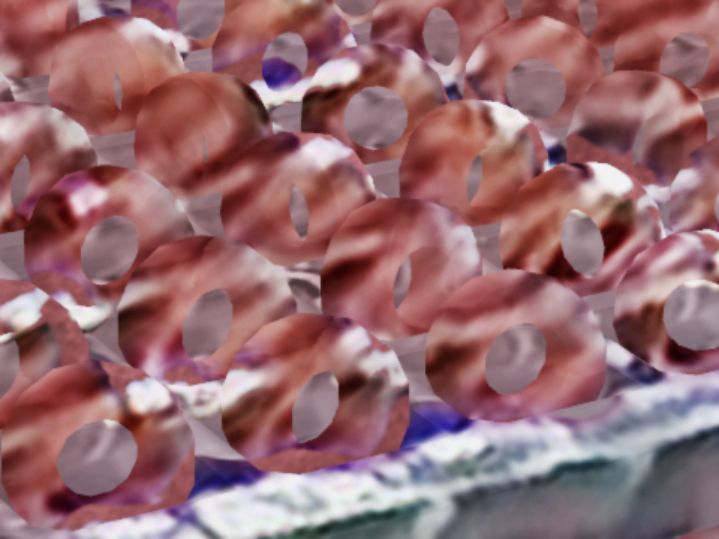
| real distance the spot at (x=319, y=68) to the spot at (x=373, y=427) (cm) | 13.8 |
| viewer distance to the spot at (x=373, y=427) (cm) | 52.9 |
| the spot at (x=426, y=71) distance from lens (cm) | 65.2 |
